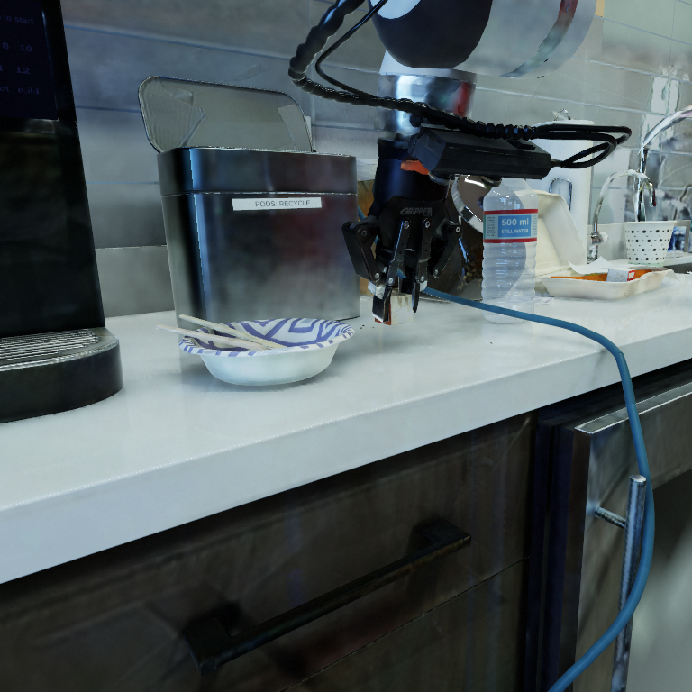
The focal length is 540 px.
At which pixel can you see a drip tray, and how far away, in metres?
(77, 366), 0.398 metres

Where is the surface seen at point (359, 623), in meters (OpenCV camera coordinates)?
(0.010, 0.217, 0.424)

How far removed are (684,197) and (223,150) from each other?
1706mm

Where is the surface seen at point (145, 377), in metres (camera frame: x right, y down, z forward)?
(-0.180, 0.028, 0.485)

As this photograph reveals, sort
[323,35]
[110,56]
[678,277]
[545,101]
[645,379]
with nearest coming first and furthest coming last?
1. [323,35]
2. [645,379]
3. [110,56]
4. [678,277]
5. [545,101]

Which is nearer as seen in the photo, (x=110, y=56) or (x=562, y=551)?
(x=562, y=551)

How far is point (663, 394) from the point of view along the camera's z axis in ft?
1.826

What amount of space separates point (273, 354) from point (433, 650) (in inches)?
11.99

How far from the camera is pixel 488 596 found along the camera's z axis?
1.685 ft

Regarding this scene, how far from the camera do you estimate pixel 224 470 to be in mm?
324

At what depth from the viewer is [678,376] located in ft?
2.089

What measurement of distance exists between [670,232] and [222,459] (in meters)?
1.032

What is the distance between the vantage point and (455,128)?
44.5 cm

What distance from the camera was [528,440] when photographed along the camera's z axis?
0.506 metres

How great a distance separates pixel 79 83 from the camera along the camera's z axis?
774 mm

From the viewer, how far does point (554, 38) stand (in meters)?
0.391

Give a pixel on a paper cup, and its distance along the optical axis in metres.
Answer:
(641,244), 1.043 metres

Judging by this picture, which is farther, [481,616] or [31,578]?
[481,616]

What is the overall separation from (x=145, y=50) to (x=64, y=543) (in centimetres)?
78.0

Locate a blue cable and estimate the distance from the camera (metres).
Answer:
(632, 602), 0.443 metres
